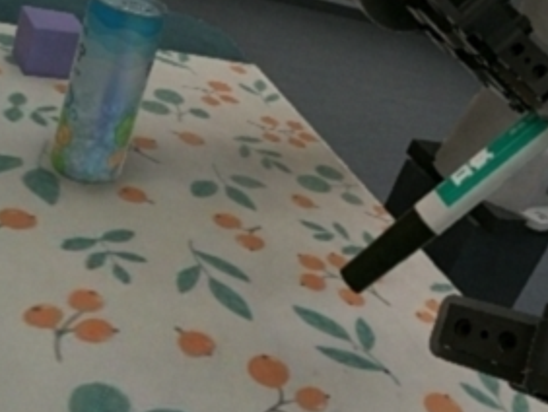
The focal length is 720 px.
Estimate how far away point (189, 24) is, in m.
1.026
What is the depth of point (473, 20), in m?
0.297
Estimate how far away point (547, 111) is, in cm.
28.4
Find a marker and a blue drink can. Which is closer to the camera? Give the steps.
Marker: pixel (486, 171), depth ≈ 29.5 cm
Blue drink can: pixel (119, 63), depth ≈ 51.6 cm
Compare the depths: 29.5 < 51.6
Answer: marker
